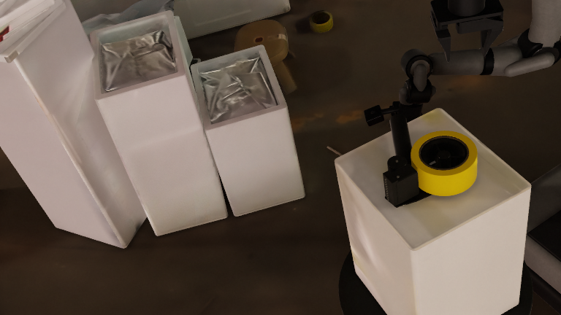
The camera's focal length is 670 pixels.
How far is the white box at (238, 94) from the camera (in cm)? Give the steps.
Real span ≈ 39.8 cm
Edge pixels: (227, 54), (260, 166)
Apparent span = sqrt((260 - 227)^2 + (166 - 54)^2) = 117 px
Depth = focal length * real span / apparent span = 670 * 39.8 / 117 = 227.9 cm
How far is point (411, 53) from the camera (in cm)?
153.6
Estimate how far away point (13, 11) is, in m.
1.594
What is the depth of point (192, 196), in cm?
218.3
